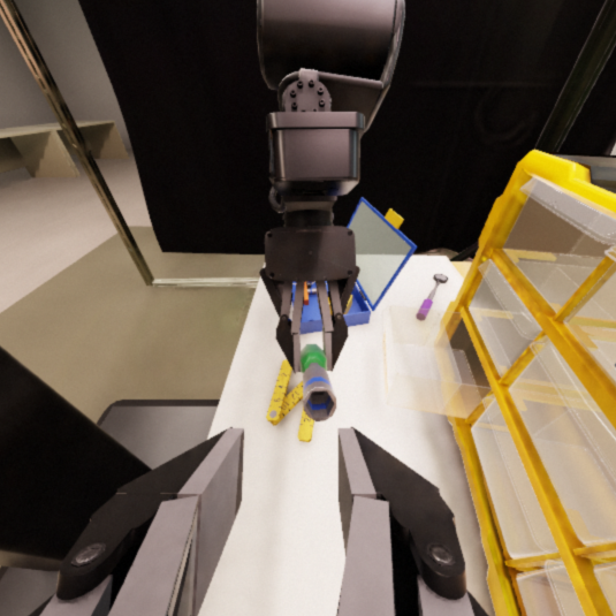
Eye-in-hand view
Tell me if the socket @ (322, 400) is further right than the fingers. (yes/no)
yes
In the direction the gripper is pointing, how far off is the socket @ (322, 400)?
roughly 6.8 centimeters
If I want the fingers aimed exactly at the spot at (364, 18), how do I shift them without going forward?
right 4.9 centimeters, up 29.2 centimeters
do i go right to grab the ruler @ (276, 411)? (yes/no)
no
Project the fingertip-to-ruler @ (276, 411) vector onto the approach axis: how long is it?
roughly 25.6 centimeters
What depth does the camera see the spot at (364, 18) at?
roughly 19.6 centimeters
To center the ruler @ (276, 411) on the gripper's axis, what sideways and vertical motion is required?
left 4.3 centimeters, down 7.3 centimeters
